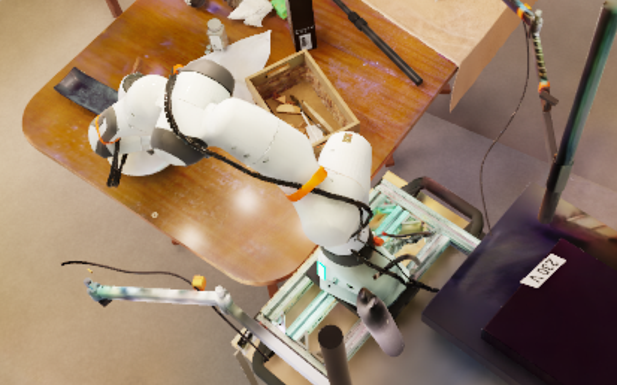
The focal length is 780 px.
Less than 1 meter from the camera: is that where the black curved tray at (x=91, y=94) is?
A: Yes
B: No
B: No
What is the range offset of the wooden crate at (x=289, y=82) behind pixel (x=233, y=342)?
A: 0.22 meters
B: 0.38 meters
B: 0.38 meters
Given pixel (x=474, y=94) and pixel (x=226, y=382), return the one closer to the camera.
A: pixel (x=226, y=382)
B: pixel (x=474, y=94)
A: pixel (x=226, y=382)
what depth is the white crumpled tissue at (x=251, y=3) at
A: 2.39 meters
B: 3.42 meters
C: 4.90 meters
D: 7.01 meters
A: 2.39 meters
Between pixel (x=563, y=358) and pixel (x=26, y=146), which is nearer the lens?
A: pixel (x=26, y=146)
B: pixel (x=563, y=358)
B: pixel (x=563, y=358)
